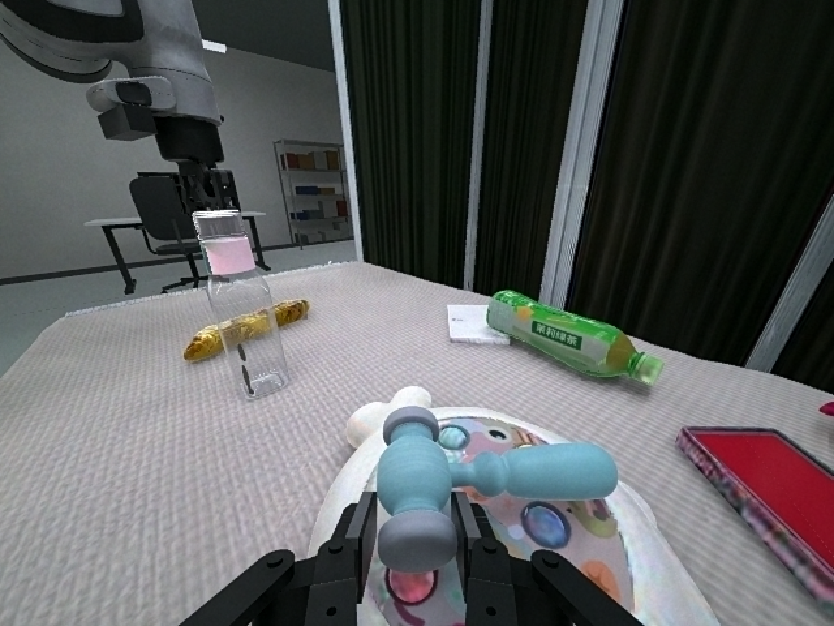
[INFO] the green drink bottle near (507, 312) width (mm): 63
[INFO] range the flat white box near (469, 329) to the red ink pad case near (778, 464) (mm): 332
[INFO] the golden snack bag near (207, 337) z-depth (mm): 429
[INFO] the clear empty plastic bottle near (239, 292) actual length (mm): 179
